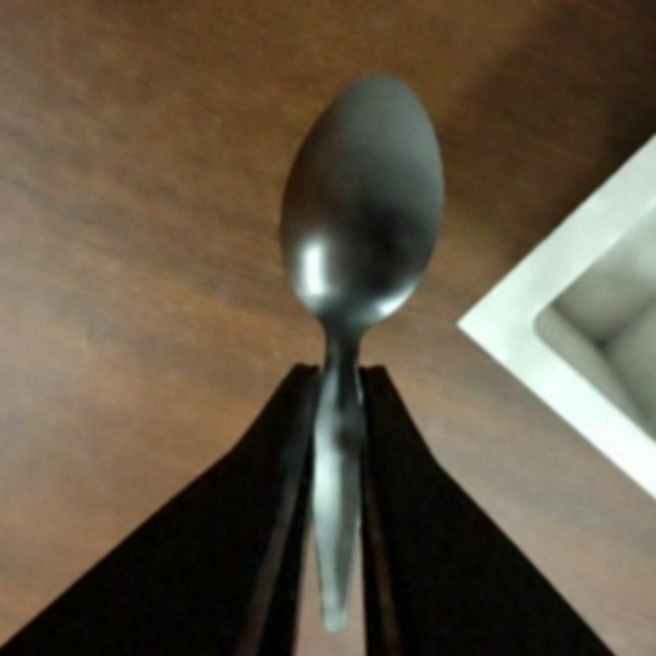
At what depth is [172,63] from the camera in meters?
0.166

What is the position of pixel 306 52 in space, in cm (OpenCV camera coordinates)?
(-0.9, -11.5, 16.3)

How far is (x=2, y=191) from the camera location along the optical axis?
0.195 meters

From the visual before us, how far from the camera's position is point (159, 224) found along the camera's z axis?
20.0cm

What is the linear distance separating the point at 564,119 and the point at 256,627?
19.7 centimetres

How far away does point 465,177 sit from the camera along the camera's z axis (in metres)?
0.186

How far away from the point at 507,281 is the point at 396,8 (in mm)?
113

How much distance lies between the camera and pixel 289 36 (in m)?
0.160

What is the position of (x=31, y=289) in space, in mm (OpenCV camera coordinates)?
(-142, -25, 218)

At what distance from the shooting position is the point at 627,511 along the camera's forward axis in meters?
0.266

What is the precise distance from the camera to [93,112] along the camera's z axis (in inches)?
6.96

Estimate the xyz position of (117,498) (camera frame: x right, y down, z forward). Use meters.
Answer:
(-0.114, 0.079, 0.276)

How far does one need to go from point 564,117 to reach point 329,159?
0.497 ft

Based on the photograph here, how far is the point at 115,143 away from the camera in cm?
18.3

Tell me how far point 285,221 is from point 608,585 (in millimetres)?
299

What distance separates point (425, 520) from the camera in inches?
2.19
